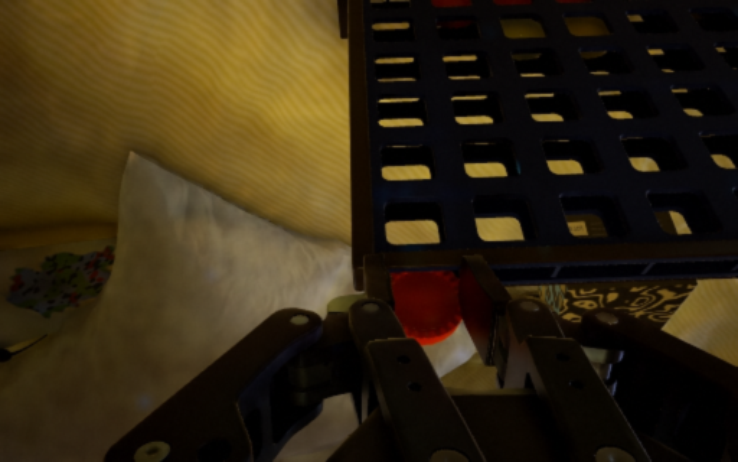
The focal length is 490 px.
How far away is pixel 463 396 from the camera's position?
0.098 m

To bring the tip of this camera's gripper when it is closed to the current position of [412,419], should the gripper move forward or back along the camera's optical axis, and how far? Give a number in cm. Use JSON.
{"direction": "back", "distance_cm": 9.4}

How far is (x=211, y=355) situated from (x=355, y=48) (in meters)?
0.356

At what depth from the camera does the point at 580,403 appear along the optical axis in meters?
0.087

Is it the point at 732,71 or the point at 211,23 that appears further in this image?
the point at 211,23

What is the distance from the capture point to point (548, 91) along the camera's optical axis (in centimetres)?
23.4

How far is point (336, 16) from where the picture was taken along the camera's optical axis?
36.1cm

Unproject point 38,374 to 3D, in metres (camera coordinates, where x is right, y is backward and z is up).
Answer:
(-0.431, -0.635, -0.187)

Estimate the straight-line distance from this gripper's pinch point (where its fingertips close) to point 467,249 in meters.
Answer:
0.022

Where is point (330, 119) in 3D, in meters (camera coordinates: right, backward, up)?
(-0.032, -0.414, 0.095)

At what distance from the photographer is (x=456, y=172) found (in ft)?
0.665

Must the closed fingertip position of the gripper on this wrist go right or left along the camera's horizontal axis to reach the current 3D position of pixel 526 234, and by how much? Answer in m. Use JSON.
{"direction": "right", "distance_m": 0.046}

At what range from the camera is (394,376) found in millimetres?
93

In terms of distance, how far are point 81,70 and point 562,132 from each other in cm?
33.5

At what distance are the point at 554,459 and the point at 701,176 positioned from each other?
0.170 metres

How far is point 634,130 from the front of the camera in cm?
21.6

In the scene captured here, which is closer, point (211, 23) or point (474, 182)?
point (474, 182)

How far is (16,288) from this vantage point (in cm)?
56.8

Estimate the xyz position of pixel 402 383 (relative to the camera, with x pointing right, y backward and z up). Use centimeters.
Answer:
(0.6, -9.1, -2.8)

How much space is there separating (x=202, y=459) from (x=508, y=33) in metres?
0.261

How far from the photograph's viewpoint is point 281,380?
125 mm

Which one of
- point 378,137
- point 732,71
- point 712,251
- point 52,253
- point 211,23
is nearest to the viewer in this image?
point 712,251

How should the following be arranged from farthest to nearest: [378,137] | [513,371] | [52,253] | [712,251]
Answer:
[52,253]
[378,137]
[712,251]
[513,371]

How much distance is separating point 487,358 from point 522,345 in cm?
3.4

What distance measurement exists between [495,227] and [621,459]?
1.629 ft

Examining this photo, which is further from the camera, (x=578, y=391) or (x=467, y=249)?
(x=467, y=249)

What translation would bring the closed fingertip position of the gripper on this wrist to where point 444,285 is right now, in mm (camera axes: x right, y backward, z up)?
(9, -4, -1)
